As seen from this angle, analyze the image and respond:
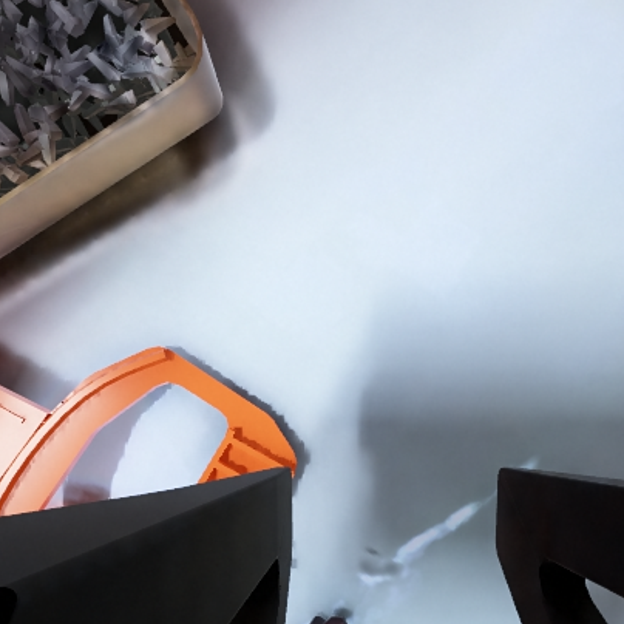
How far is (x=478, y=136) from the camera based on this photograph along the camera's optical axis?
101 mm

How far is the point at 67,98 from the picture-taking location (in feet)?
0.281

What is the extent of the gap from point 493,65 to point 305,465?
10.9 cm

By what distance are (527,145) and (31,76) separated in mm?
105

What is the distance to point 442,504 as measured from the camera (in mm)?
111

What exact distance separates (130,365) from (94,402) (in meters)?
0.011

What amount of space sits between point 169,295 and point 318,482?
62 millimetres

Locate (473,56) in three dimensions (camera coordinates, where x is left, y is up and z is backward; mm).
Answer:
(-38, 60, -99)

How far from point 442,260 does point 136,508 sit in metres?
0.092

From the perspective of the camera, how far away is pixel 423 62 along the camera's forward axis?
0.100 metres

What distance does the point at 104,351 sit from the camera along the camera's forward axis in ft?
0.363

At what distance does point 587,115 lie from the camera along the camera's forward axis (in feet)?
0.325

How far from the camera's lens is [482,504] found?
0.363 ft

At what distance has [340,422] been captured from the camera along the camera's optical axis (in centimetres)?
11.0

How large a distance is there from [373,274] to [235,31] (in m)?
0.065

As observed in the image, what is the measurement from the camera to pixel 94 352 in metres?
0.111

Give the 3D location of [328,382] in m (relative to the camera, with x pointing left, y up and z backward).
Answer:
(-0.004, -0.018, -0.109)

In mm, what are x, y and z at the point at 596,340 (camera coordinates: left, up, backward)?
(-73, -7, -105)
